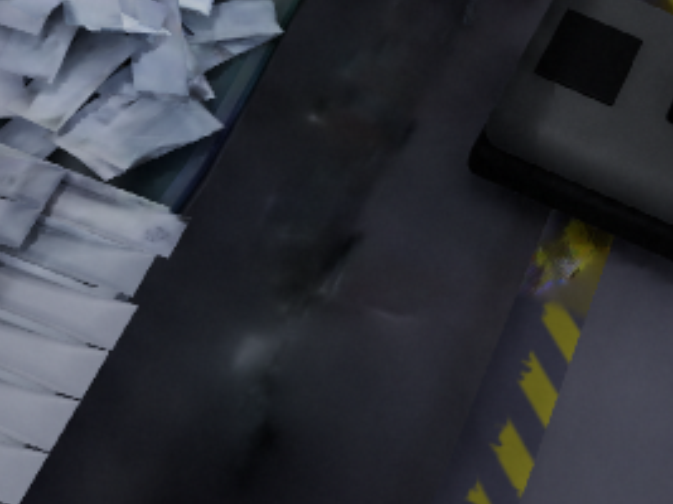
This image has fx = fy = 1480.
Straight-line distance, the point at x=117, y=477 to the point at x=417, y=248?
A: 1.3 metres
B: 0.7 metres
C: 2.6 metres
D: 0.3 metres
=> B
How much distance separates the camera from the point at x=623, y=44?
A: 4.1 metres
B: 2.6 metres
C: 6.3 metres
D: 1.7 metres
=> B
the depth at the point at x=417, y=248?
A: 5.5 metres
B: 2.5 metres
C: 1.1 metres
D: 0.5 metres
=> B
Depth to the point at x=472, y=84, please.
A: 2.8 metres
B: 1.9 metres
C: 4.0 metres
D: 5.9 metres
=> A
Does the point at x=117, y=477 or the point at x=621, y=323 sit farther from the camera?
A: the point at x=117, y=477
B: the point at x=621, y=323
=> B
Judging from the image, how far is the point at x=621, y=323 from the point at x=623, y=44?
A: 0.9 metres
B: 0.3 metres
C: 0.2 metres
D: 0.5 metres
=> D
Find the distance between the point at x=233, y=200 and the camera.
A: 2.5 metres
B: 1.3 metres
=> A
